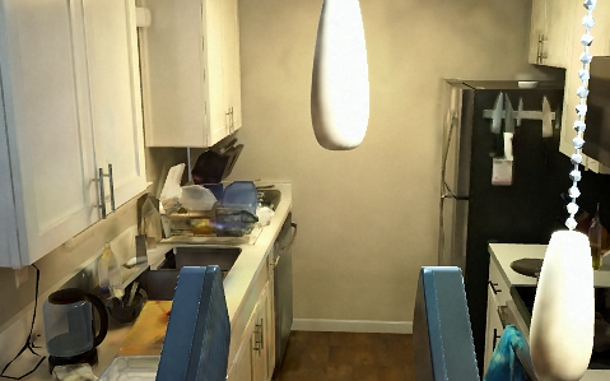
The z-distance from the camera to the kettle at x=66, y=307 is 77.2 inches.
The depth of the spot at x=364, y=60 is 6.8 inches.
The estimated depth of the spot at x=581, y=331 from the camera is 6.5 inches.
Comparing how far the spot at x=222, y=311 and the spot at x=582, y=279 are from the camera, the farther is the spot at x=582, y=279.
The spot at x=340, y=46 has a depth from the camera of 6.7 inches.
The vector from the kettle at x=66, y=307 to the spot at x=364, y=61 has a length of 77.3 inches.
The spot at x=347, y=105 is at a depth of 6.8 inches.
